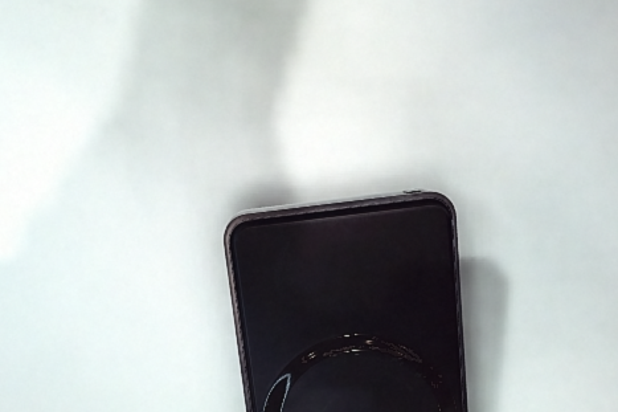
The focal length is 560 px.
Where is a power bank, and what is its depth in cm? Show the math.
Position in the image: (339, 331)
Edge pixels: (243, 389), (465, 375)
Apparent size = √((465 - 243)² + (389 - 375)²) = 222 px
True size ≈ 6.9 cm
Distance = focal length · true size / apparent size = 560 · 6.9 / 222 = 17.4 cm
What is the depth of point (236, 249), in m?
0.167
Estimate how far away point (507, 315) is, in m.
0.187
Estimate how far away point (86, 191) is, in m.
0.183
